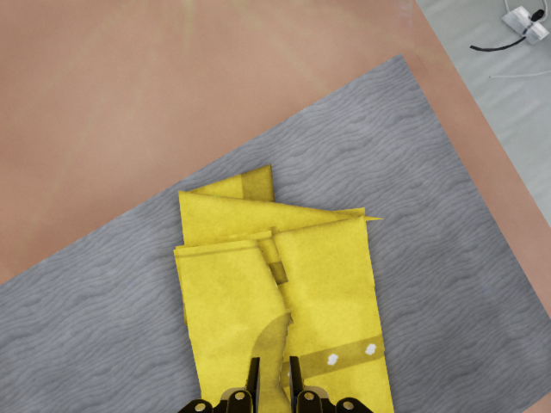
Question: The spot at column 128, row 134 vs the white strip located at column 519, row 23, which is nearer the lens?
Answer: The spot at column 128, row 134

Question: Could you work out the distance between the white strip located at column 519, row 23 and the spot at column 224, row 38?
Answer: 154.6 cm

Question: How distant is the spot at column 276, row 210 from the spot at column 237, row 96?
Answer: 17.8 cm

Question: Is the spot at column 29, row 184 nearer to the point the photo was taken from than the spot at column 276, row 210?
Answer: No

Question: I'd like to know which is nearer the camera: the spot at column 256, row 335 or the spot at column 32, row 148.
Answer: The spot at column 256, row 335

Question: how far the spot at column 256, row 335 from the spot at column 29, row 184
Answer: 31.6 cm

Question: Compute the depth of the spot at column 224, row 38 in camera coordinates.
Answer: 30.8 cm

